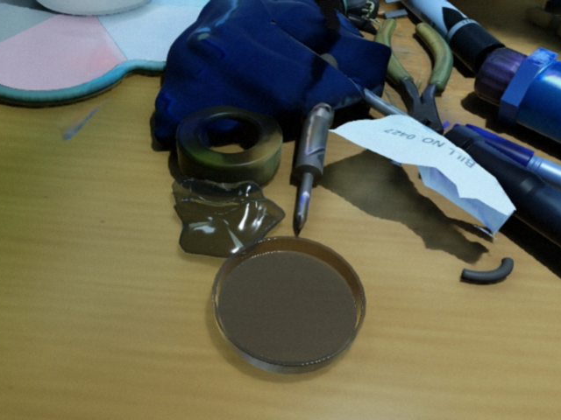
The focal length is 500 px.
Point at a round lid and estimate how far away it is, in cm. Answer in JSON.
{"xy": [307, 296], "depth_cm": 17.7}
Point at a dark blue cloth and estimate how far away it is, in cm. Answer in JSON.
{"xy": [214, 51], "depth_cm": 23.5}
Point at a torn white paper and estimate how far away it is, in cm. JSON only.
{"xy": [450, 182], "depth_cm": 19.5}
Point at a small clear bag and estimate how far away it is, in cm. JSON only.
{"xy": [216, 218], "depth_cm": 19.1}
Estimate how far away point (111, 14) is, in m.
0.308
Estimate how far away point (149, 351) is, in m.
0.162
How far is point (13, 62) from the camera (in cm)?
26.5
